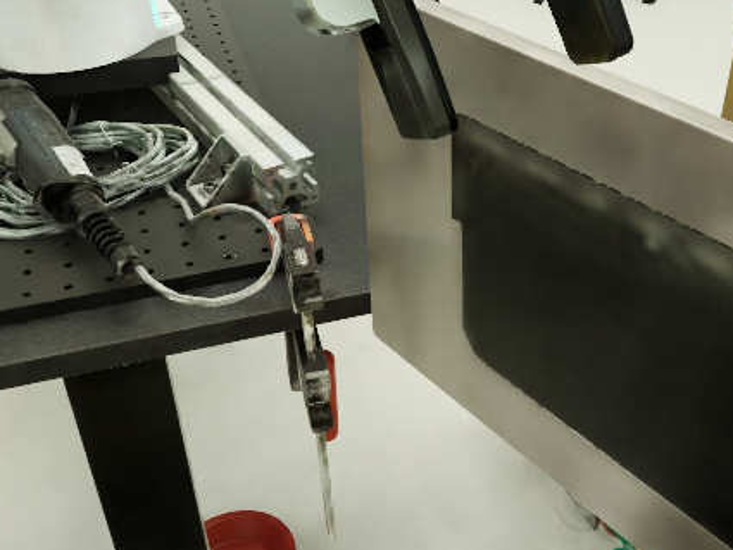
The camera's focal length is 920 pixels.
The range from the camera to the black cylinder seen at (66, 190) is 0.63m.
Looking through the camera, the grey cable seen at (112, 181) is about 0.67m away.
The point at (563, 530) lies at roughly 1.30m from the camera.
